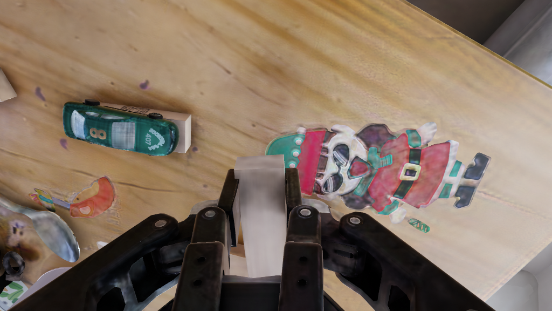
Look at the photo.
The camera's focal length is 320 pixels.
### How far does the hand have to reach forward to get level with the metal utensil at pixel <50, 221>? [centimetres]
7.4

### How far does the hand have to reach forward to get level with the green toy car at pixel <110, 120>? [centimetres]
4.0

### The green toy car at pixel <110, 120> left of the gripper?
yes

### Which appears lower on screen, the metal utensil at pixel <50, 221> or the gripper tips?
the metal utensil at pixel <50, 221>

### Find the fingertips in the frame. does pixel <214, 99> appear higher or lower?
higher

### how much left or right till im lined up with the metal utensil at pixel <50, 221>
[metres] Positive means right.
-0.185

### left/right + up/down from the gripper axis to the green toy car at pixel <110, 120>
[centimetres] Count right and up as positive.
(-9.6, 2.1)

